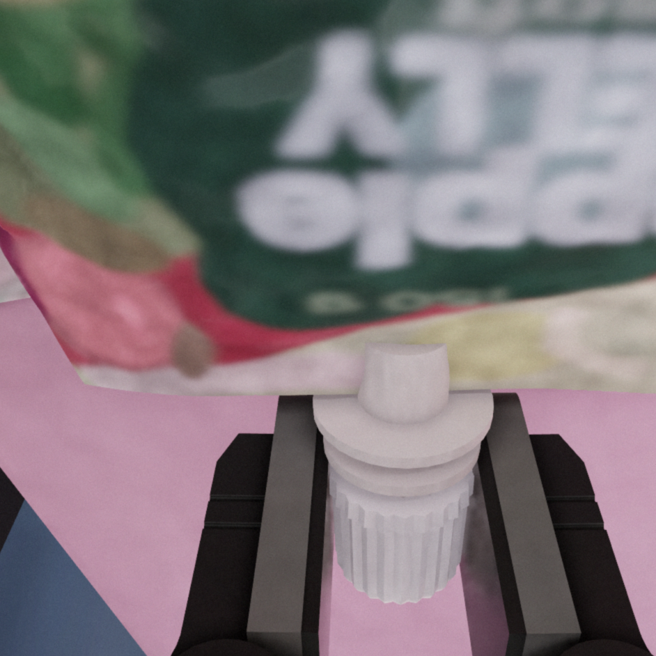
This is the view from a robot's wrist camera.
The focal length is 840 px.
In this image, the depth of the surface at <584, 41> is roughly 2.3 in.
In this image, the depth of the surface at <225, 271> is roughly 2.9 in.
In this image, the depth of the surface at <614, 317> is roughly 3.2 in.
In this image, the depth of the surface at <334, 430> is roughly 3.5 in.
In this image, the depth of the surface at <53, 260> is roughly 3.1 in.
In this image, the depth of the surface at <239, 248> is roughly 2.8 in.
